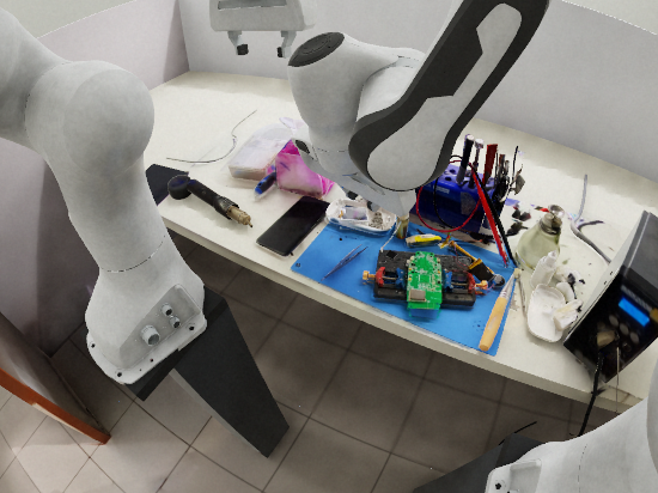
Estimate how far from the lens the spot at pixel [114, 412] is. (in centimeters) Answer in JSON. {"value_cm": 114.5}
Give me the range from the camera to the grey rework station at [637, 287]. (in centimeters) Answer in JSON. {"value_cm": 31.0}
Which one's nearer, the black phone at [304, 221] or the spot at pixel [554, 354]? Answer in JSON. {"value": "spot at pixel [554, 354]"}
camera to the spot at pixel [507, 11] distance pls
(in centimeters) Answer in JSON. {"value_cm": 18.8}
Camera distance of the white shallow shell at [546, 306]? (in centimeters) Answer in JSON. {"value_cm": 49.1}
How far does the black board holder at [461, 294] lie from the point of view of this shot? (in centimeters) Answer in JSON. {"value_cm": 51.6}
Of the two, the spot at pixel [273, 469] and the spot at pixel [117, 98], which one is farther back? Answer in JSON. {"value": "spot at pixel [273, 469]"}
